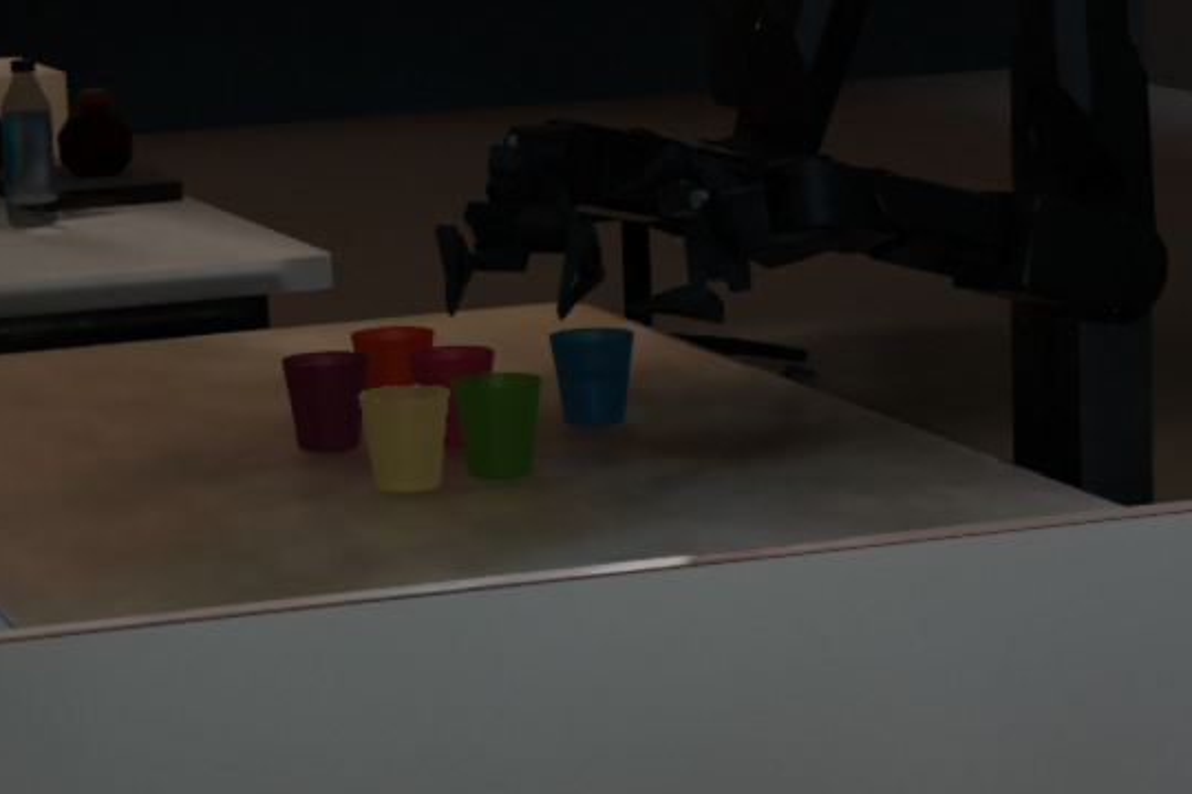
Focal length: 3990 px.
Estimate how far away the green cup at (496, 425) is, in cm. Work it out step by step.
Real size ≈ 6.7 cm
Edge pixels: (459, 425), (536, 425)
Apparent size = 536 − 459 = 77 px
Depth = focal length × real size / apparent size = 3990 × 6.7 / 77 = 347.2 cm
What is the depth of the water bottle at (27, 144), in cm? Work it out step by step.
Real size ≈ 21.4 cm
Edge pixels: (22, 60), (32, 228)
Apparent size = √((32 − 22)² + (228 − 60)²) = 168 px
Depth = focal length × real size / apparent size = 3990 × 21.4 / 168 = 508.2 cm
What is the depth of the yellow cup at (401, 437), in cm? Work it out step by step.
Real size ≈ 6.6 cm
Edge pixels: (366, 437), (443, 437)
Apparent size = 443 − 366 = 77 px
Depth = focal length × real size / apparent size = 3990 × 6.6 / 77 = 342.0 cm
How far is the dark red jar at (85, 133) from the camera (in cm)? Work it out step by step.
Real size ≈ 10.4 cm
Edge pixels: (57, 133), (134, 133)
Apparent size = 134 − 57 = 77 px
Depth = focal length × real size / apparent size = 3990 × 10.4 / 77 = 538.9 cm
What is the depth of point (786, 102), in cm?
386.1
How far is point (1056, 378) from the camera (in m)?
3.803
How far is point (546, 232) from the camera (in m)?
3.560
